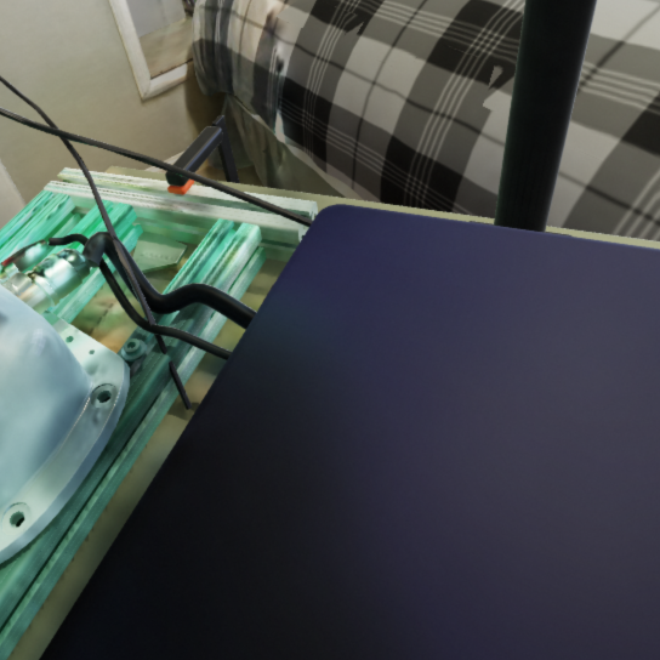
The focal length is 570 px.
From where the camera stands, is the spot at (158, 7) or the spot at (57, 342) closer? The spot at (57, 342), by the look of it.
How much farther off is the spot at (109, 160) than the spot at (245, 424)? Close to 149.4 cm.
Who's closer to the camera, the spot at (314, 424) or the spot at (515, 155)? The spot at (314, 424), I think.
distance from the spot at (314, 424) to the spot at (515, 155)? Estimated: 27.1 cm.
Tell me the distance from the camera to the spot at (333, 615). Somewhere near 13.0 cm.
